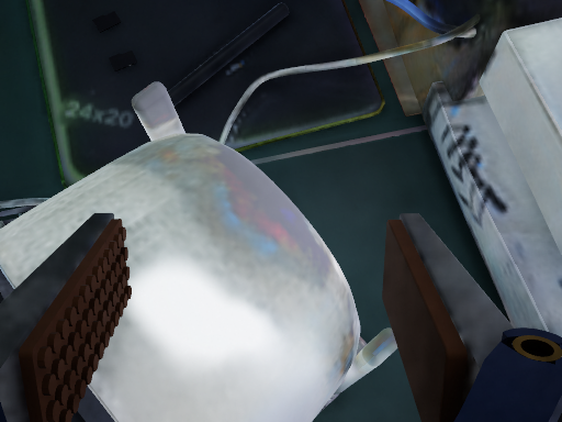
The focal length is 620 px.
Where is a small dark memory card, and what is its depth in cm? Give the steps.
Location: (110, 22)
Edge pixels: (96, 26), (117, 15)
Size in pixels = sqrt((117 - 96)^2 + (26 - 15)^2) = 24 px
Real size ≈ 1.5 cm
Distance from the camera = focal length * real size / size in pixels = 620 * 1.5 / 24 = 38.8 cm
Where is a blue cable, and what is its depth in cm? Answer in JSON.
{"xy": [431, 22], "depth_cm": 30.9}
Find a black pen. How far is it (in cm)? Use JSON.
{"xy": [177, 96], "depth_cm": 36.2}
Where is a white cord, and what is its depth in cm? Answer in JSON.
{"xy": [374, 57], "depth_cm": 31.5}
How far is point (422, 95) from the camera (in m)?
0.36
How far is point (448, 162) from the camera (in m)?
0.34
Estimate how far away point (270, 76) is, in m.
0.36
